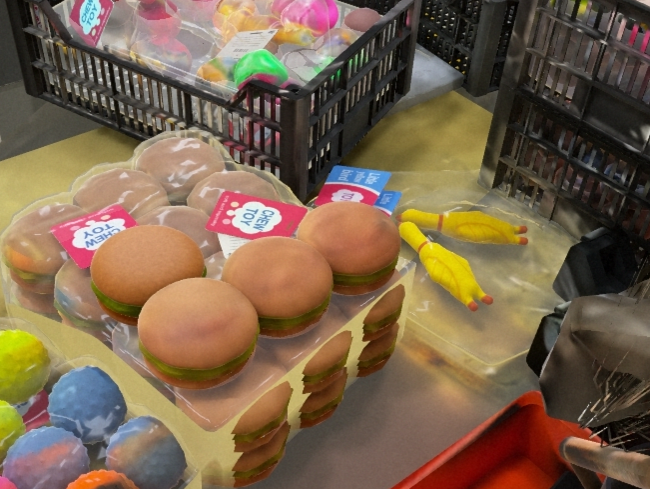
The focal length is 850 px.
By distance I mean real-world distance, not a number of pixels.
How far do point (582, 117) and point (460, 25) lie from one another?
13.18 inches

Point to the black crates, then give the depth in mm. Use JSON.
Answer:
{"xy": [505, 115], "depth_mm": 925}

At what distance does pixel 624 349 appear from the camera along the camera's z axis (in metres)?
0.355

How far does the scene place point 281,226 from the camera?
0.752 metres

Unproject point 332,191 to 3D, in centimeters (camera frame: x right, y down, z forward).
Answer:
(0.9, -5.6, 91.1)

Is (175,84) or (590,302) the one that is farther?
(175,84)

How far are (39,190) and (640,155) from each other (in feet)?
2.058

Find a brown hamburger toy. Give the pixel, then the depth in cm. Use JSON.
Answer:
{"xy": [133, 269], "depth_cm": 64.9}

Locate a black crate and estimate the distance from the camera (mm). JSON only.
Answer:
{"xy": [27, 46], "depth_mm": 986}

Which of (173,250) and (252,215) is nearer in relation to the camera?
(173,250)

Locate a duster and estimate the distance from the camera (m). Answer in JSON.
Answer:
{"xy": [605, 352], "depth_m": 0.362}

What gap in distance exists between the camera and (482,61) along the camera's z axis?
1113 mm

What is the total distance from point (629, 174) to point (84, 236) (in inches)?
21.34

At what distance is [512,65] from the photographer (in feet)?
2.922

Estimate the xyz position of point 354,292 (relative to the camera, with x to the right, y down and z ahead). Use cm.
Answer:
(2.5, 4.0, 70.2)

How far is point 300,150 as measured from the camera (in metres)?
0.860

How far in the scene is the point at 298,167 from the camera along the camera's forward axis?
2.866 feet

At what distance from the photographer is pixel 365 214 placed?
71.6cm

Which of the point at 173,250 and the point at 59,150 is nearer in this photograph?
the point at 173,250

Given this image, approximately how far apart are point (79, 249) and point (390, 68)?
18.47 inches

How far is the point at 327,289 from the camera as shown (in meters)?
0.664
